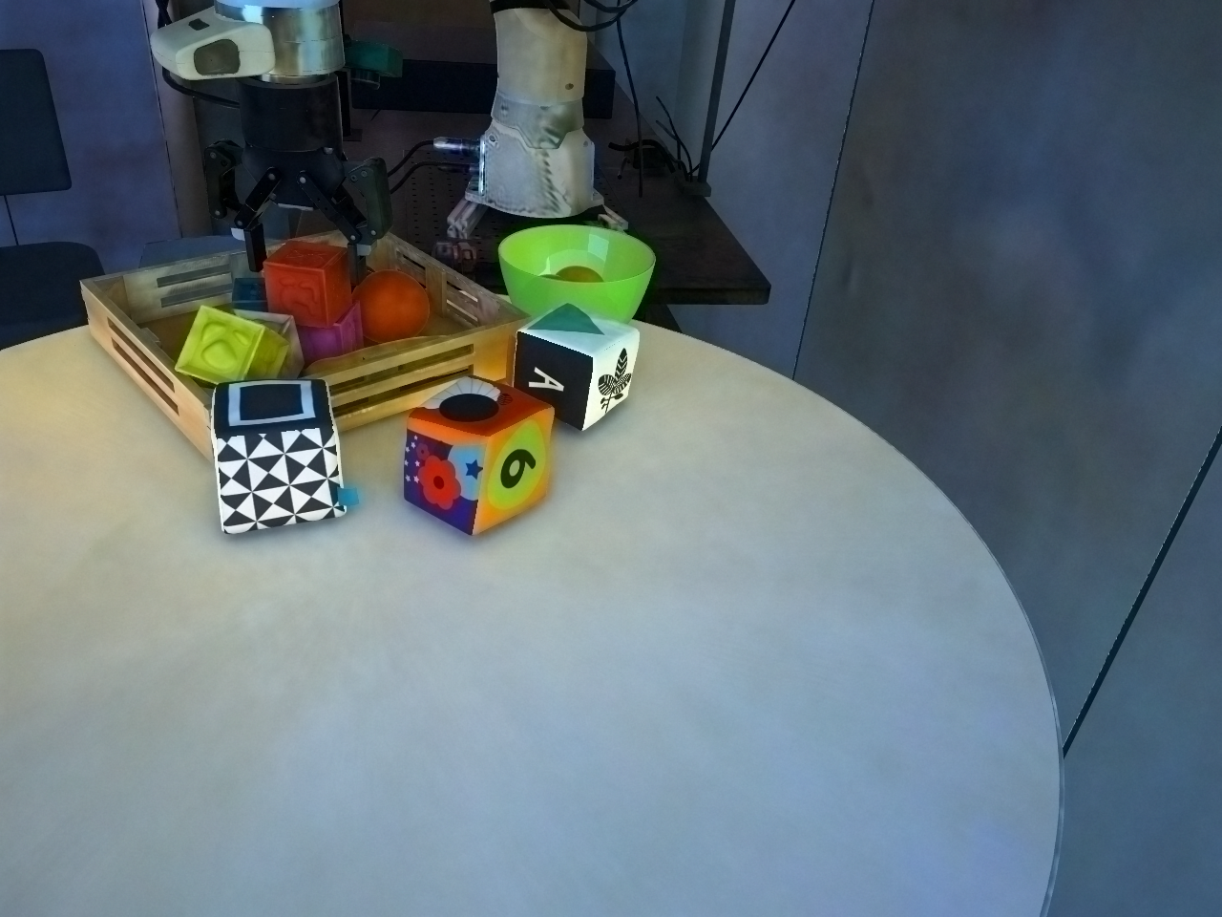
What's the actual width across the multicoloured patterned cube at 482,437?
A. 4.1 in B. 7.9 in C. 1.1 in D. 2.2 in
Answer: A. 4.1 in
